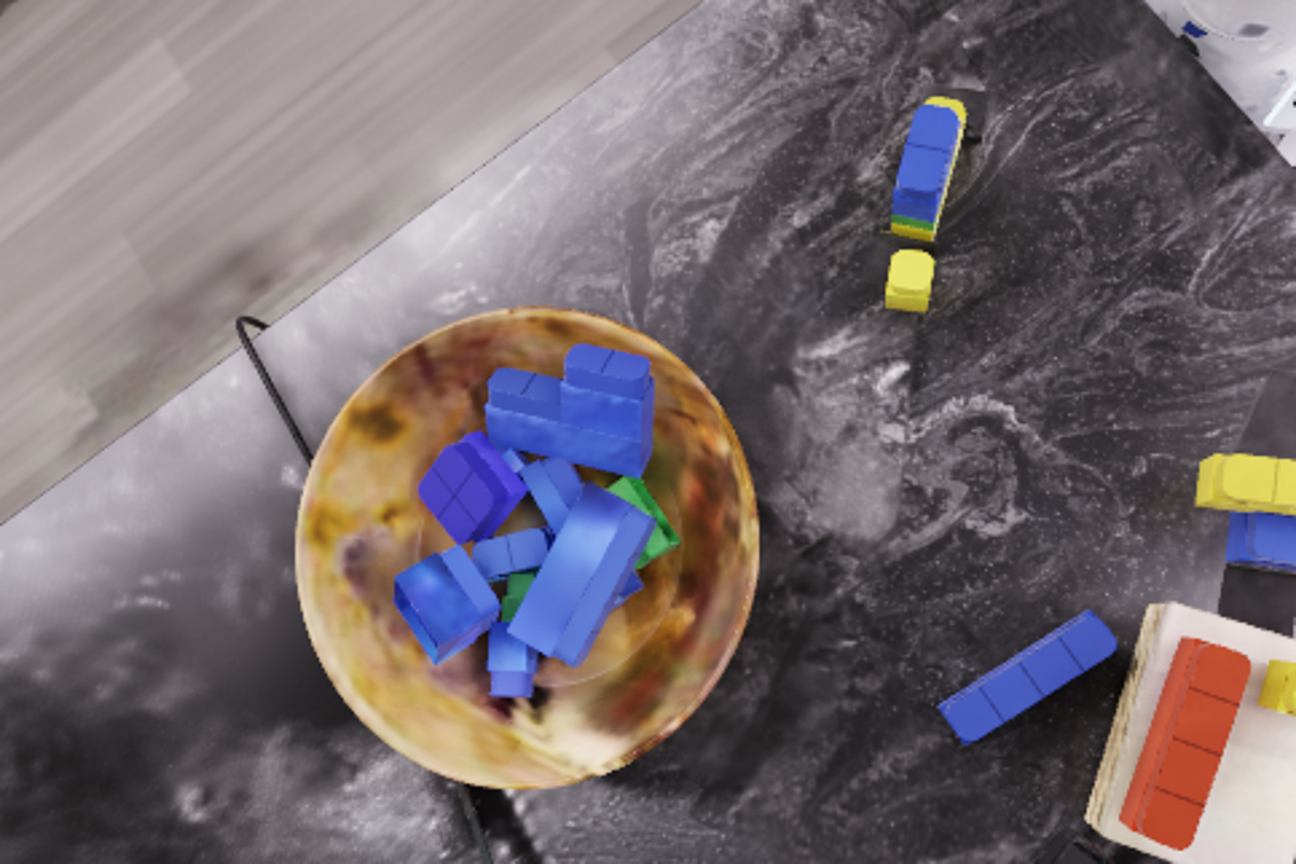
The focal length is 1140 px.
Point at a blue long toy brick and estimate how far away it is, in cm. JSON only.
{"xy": [1007, 690], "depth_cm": 78.5}
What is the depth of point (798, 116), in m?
0.912
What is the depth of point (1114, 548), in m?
0.816
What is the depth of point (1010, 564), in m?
0.830
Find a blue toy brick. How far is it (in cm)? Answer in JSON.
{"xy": [449, 605], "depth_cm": 84.6}
